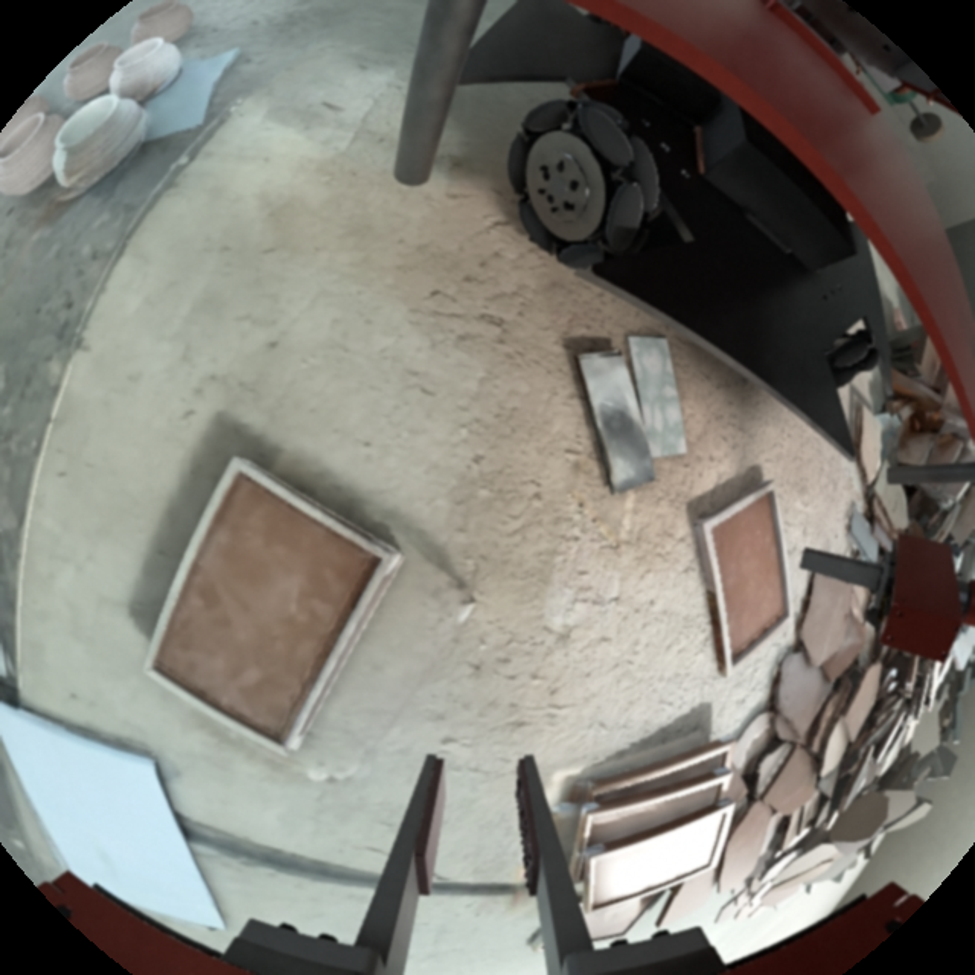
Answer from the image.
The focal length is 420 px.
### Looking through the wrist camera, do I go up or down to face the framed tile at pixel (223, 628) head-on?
up

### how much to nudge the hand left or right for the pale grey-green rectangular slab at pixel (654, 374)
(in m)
0.160 right

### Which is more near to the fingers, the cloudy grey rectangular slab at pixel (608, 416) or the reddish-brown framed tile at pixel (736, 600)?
cloudy grey rectangular slab

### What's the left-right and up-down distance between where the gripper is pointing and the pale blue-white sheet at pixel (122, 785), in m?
0.338 left, 0.162 down

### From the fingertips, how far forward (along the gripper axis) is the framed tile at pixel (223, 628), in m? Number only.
0.111

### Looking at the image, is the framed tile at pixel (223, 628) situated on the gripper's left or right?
left

